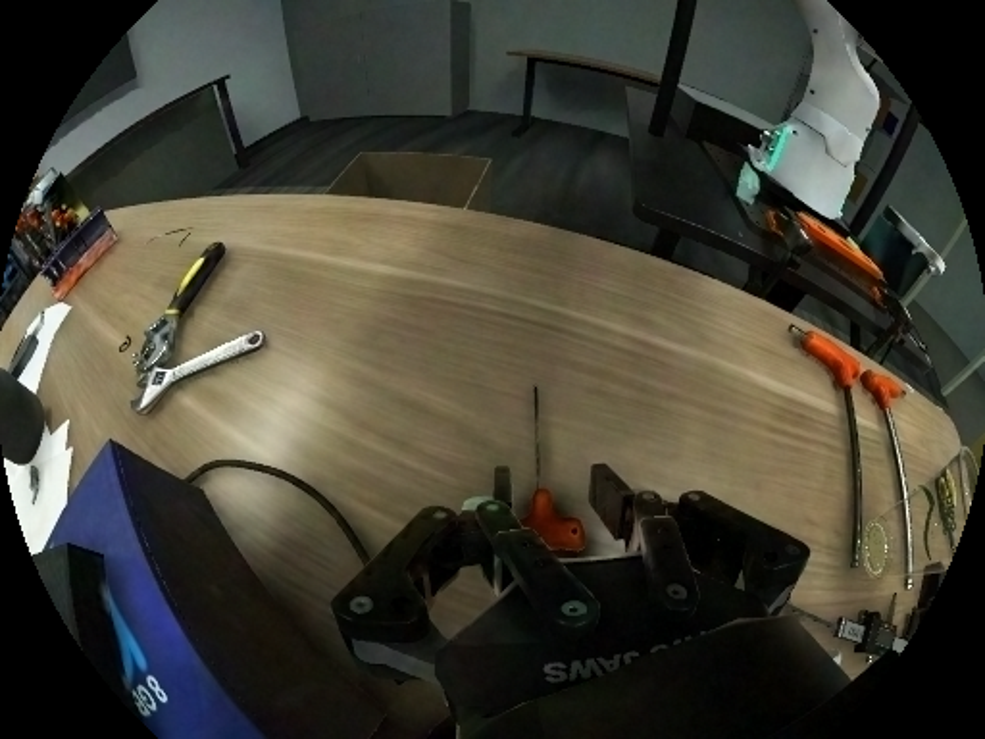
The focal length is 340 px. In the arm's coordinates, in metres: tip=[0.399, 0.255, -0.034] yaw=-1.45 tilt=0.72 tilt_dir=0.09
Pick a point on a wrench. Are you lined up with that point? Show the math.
Wrench: pixel (154, 380)
Where the gripper would land, going straight down: (544, 489)
Offset right in the image ≈ -0.309 m
Offset up in the image ≈ 0.057 m
Image right, in the arm's axes = (cos(yaw), sin(yaw)) = (cos(-1.45), sin(-1.45)) = (0.121, -0.993)
Image up, in the arm's axes = (-sin(yaw), cos(yaw)) = (0.993, 0.121)
Move = offset right × image right + offset up × image up = -0.309 × (0.121, -0.993) + 0.057 × (0.993, 0.121) = (0.019, 0.314) m
New position = tip + move = (0.399, 0.255) + (0.019, 0.314) = (0.418, 0.569) m
Length of the move = √(0.019² + 0.314²) = 0.315 m
Lined up (within 0.02 m)? 0.315 ≥ 0.02, so no
